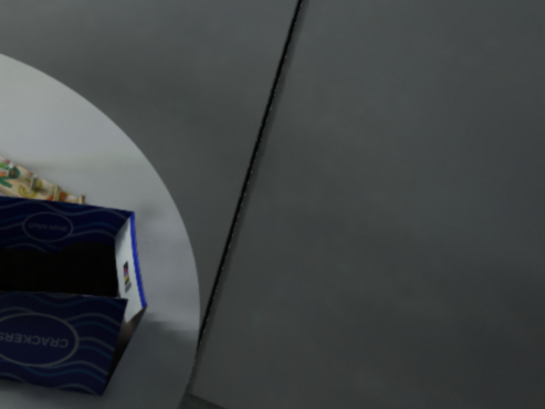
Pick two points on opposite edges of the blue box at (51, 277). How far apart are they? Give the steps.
Physical size ~ 27.6 cm
Edge pixels: (36, 385), (63, 202)
Size in pixels = sqrt((63 - 36)**2 + (385 - 202)**2) = 185 px
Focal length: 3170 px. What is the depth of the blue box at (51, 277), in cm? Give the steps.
Depth = focal length * physical size / size in pixels = 3170 * 27.6 / 185 = 472.9 cm
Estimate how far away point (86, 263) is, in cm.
459.1
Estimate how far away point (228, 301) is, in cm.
555.9
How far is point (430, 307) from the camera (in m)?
5.335
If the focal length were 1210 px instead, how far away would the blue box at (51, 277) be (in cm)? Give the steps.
Depth = focal length * physical size / size in pixels = 1210 * 27.6 / 185 = 180.5 cm
